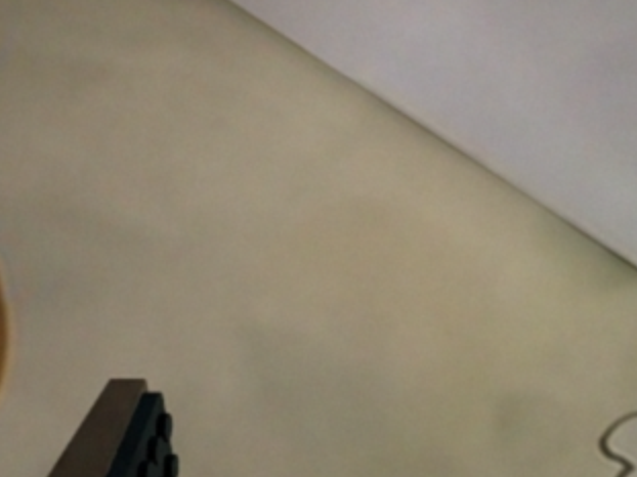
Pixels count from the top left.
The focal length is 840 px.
Prompt: Depth reading at the spot at pixel 617,191 in cm?
Response: Its depth is about 38.4 cm.

Prompt: How far is the spot at pixel 588,205 from where the picture was taken in cm?
Response: Estimated at 39.6 cm.

Prompt: Give me the range from the camera to the spot at pixel 617,15. (Unit: cm)
Response: Close to 32.9 cm.

Prompt: Tell me how far into the scene the spot at pixel 629,224 sits, measured from the camera. (Unit: cm)
Response: Around 39.5 cm.

Prompt: I need the actual distance from the spot at pixel 617,191 to the spot at pixel 617,15, not the on-screen one. (Unit: cm)
Response: 8.9 cm

